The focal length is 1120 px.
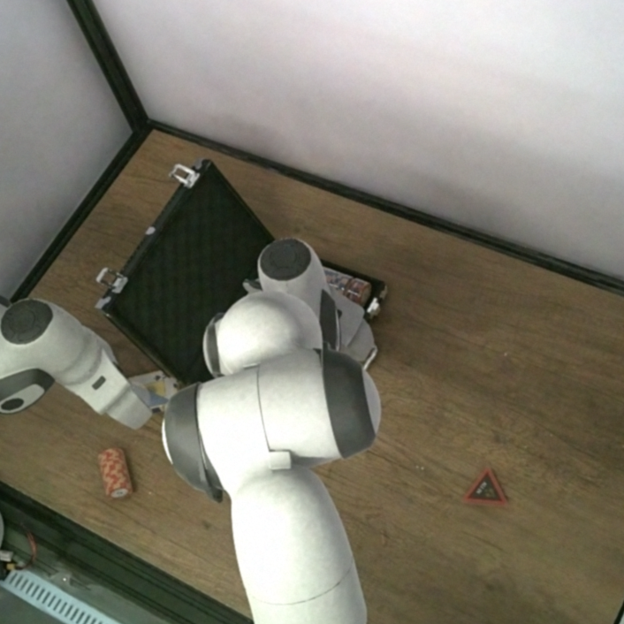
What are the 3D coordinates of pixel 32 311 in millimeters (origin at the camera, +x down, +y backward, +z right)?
(-1, -1508, -376)

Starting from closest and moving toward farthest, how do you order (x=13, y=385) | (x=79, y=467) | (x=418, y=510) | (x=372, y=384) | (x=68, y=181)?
(x=372, y=384)
(x=13, y=385)
(x=418, y=510)
(x=79, y=467)
(x=68, y=181)

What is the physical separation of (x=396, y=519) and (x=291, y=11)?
29.87 inches

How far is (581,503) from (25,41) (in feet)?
3.75

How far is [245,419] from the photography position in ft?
3.54

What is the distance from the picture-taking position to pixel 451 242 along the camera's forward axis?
186.0 cm

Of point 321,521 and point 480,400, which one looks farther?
point 480,400

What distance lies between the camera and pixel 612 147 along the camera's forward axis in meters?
1.53

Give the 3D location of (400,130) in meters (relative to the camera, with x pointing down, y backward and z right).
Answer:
(-0.285, -1.760, 0.139)

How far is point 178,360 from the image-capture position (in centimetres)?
177.6

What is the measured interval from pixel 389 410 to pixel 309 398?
664 millimetres

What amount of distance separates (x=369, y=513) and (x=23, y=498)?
0.55 m

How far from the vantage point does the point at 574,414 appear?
5.467 ft

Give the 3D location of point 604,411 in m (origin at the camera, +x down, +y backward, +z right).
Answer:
(0.147, -1.660, 0.432)

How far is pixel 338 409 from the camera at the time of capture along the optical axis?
107.2cm

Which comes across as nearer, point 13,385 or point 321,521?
point 321,521

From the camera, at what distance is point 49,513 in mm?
1747

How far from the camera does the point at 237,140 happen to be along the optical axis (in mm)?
2060

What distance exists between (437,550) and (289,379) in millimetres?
614

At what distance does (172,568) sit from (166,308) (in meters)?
0.39

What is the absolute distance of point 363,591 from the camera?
62.64 inches

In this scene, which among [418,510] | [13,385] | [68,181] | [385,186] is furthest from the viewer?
[68,181]

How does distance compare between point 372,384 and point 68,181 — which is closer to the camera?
point 372,384
